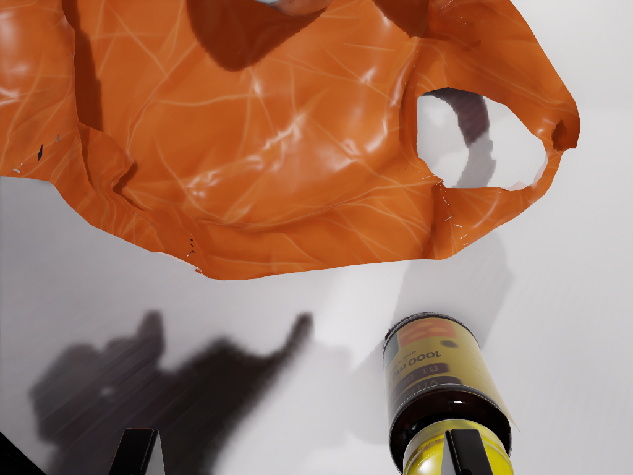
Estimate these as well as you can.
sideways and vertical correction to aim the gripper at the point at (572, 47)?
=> right by 118 millimetres, up by 60 millimetres
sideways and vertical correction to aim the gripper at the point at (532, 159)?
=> right by 105 millimetres, up by 10 millimetres
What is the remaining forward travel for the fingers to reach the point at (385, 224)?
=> around 147 millimetres
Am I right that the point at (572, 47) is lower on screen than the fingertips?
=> no
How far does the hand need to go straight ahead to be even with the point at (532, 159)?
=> around 180 millimetres
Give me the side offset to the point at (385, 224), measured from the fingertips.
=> right by 33 millimetres
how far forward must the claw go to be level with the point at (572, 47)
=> around 186 millimetres
